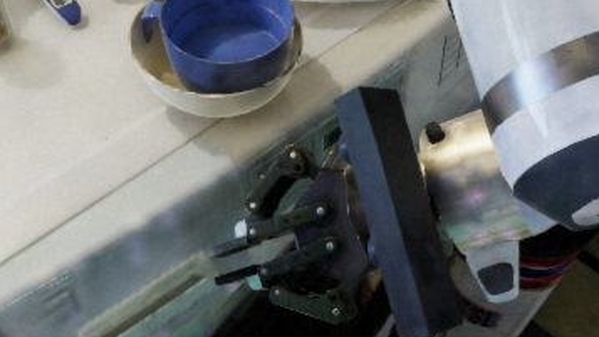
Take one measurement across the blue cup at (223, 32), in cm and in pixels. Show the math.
Actual size ≈ 10.8 cm
Edges: (166, 47), (295, 14)
Size in pixels = √((295 − 166)² + (47 − 14)²) = 133 px
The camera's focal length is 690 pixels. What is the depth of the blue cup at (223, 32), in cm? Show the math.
Depth = focal length × actual size ÷ size in pixels = 690 × 10.8 ÷ 133 = 56.0 cm
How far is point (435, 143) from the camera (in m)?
0.426
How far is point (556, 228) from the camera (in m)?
1.181
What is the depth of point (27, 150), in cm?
55.3
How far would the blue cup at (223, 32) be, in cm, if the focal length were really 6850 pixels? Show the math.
Depth = focal length × actual size ÷ size in pixels = 6850 × 10.8 ÷ 133 = 556.2 cm
